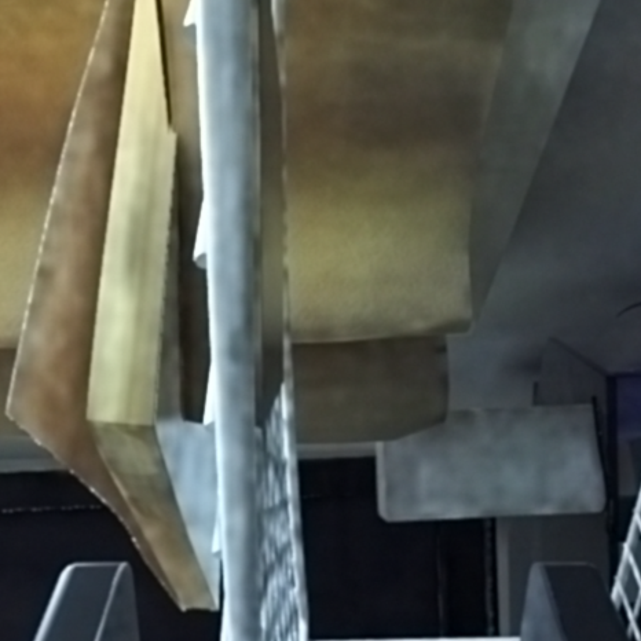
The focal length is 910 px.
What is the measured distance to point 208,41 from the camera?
9.4 centimetres

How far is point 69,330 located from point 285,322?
0.808ft

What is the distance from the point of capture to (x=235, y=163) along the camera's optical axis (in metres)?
0.101

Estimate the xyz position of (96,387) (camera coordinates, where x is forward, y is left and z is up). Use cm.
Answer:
(14.7, 3.6, -1.1)

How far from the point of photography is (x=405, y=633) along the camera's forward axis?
0.997 metres

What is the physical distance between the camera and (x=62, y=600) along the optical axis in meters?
0.089

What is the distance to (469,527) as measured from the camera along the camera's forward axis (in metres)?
0.999

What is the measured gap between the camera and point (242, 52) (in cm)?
9.5

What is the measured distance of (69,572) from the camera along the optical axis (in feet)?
0.304

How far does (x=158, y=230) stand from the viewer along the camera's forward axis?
164 millimetres

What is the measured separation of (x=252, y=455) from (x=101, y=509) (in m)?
0.906

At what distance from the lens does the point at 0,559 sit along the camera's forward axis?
3.199 feet

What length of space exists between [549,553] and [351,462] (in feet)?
0.844

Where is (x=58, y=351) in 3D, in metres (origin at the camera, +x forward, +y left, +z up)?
(0.165, 0.047, -0.006)

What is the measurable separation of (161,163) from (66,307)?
0.105 ft

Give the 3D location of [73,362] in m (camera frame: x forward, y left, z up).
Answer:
(0.170, 0.046, -0.008)

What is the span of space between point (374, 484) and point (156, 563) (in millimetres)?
784
